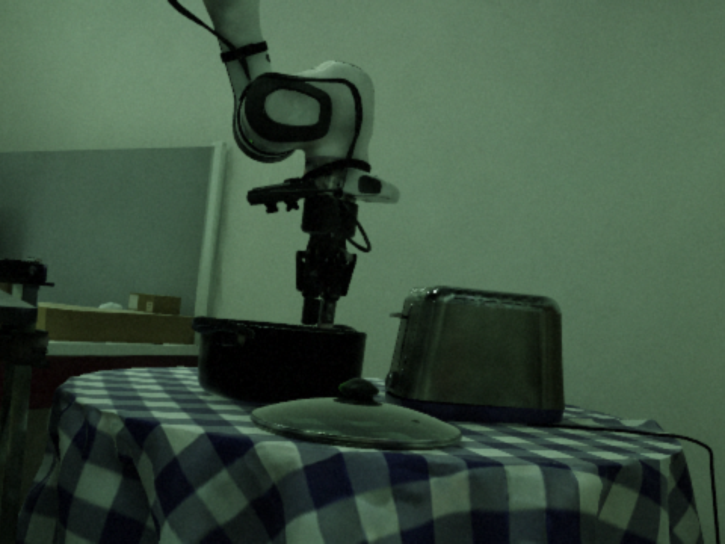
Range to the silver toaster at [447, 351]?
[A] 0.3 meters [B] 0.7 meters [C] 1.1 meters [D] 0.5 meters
C
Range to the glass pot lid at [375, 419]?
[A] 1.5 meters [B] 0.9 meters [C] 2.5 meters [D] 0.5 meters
B
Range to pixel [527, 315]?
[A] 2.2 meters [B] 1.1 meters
B
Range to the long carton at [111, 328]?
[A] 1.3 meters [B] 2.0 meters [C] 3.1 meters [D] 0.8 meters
B
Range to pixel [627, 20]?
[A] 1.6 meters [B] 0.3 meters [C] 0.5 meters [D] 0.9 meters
A
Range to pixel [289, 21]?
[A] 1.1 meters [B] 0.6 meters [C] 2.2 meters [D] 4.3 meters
C
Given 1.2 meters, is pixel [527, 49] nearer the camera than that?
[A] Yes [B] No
B
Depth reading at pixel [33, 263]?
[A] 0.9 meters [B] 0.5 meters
A
